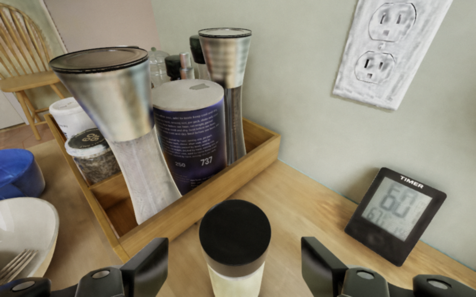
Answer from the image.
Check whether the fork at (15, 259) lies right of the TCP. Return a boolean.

False

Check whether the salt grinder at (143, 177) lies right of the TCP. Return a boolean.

False

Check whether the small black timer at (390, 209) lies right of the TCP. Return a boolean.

True

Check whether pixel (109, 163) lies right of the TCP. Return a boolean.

False

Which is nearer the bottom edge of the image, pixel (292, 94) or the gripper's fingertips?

The gripper's fingertips

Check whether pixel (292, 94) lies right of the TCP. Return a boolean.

True

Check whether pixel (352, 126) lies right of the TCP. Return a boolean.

True

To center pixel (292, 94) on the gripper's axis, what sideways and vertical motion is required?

Right by 3.1 inches, up by 5.9 inches

